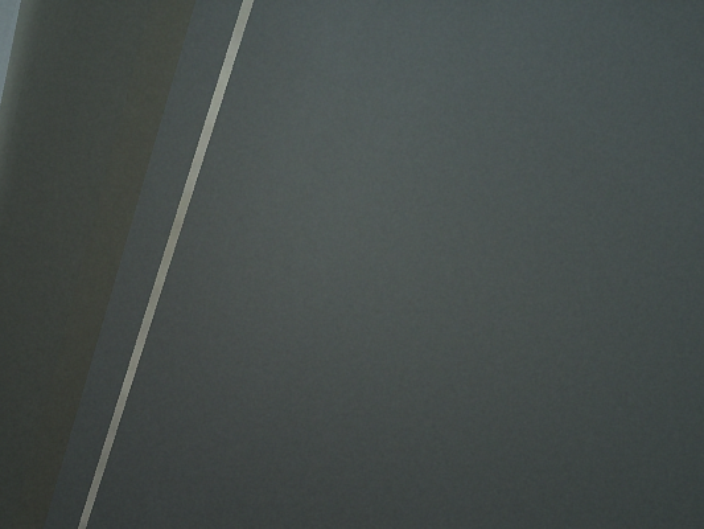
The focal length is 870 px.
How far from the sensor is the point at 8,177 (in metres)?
0.23

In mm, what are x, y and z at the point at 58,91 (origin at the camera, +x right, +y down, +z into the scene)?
(-65, -38, 193)

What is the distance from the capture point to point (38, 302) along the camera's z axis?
0.19 m

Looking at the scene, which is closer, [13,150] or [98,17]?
[98,17]

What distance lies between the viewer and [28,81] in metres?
0.22

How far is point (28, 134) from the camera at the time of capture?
21.6 centimetres

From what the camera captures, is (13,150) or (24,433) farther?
(13,150)

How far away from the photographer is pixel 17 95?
0.23m

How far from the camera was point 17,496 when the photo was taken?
0.655ft

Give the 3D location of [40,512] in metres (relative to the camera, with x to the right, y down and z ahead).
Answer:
(-0.073, 0.058, 0.203)

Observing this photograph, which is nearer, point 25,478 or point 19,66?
point 25,478

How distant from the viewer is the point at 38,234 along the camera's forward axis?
0.653ft

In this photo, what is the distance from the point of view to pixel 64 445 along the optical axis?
195 millimetres

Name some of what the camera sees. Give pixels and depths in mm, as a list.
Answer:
- dark grey band [102,80]: 166 mm

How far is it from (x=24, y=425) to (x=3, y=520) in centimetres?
2.8

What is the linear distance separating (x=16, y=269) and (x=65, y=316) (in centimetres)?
4.7

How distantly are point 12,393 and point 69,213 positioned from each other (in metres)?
0.06

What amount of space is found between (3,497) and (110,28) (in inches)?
4.59
